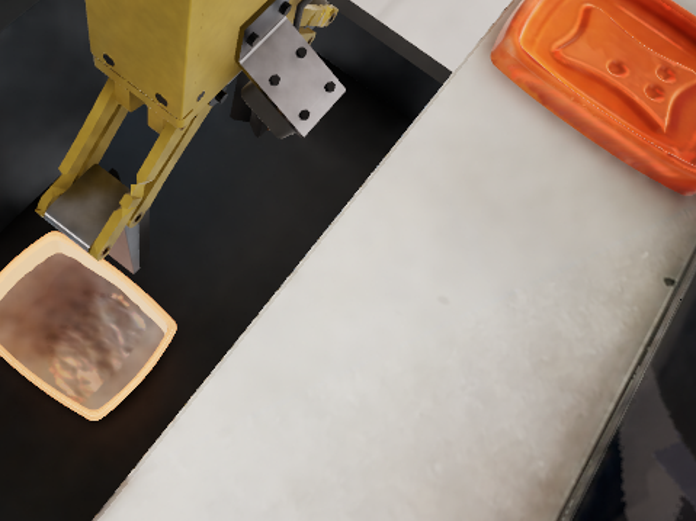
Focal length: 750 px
the spot at pixel (321, 0) camera distance (centimetres): 34.5
the orange plastic lid at (682, 95) camera distance (centimetres): 33.9
the spot at pixel (16, 170) camera distance (centimetres): 44.4
the orange plastic tub at (67, 298) camera distance (centimetres): 45.6
